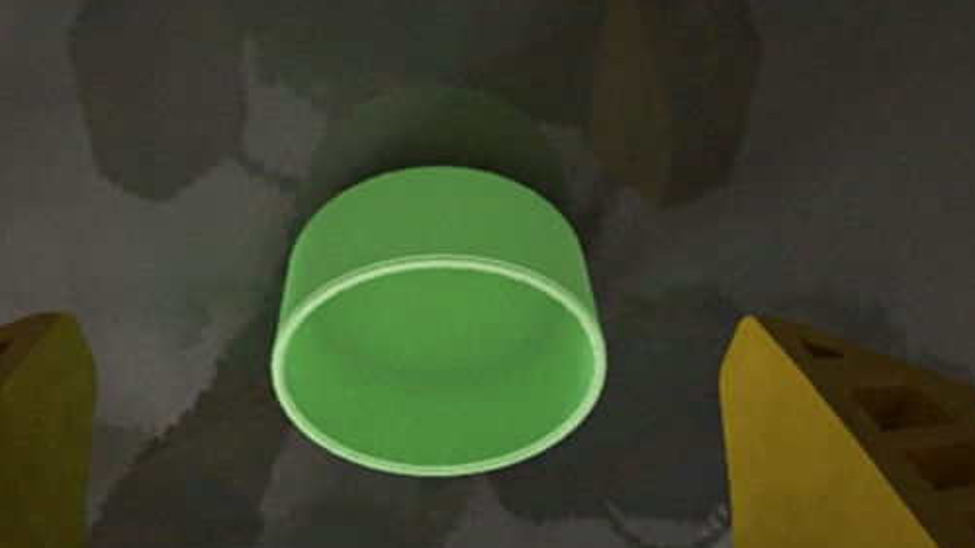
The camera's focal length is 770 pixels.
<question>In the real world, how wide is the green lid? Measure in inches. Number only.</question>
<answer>1.6</answer>
